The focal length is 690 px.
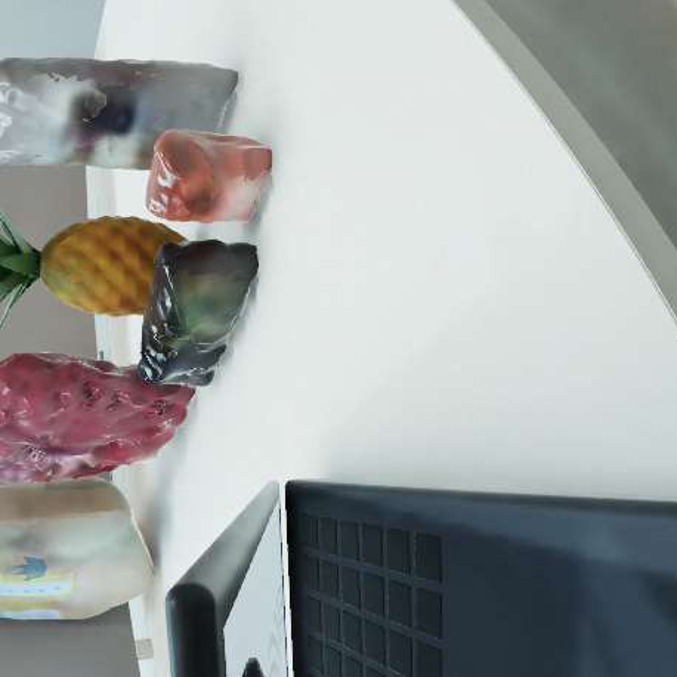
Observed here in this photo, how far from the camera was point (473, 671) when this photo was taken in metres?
0.186

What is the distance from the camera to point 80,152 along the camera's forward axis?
1.471ft

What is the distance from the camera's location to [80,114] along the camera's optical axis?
0.421 m

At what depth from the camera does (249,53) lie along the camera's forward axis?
17.38 inches

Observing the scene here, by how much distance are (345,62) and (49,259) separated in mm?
258

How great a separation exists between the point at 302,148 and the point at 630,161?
2.871ft

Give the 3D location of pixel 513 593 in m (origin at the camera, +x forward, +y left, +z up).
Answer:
(0.175, -0.048, -0.068)

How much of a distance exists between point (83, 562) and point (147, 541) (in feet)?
0.414

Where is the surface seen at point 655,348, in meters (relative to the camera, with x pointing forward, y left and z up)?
(0.162, -0.079, 0.000)

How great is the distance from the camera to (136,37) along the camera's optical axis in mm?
860

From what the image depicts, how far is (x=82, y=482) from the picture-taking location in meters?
0.577

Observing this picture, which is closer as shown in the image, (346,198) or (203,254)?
(346,198)

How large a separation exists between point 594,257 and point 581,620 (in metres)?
0.095

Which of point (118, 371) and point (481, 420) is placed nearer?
point (481, 420)

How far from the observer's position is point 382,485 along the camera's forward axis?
246 millimetres

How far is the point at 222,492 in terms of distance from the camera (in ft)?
1.518

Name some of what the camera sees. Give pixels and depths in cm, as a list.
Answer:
- grey packet (152, 102): 43.4 cm
- dark snack bag (220, 278): 39.7 cm
- pineapple (113, 257): 45.9 cm

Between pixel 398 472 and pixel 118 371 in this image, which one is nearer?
pixel 398 472
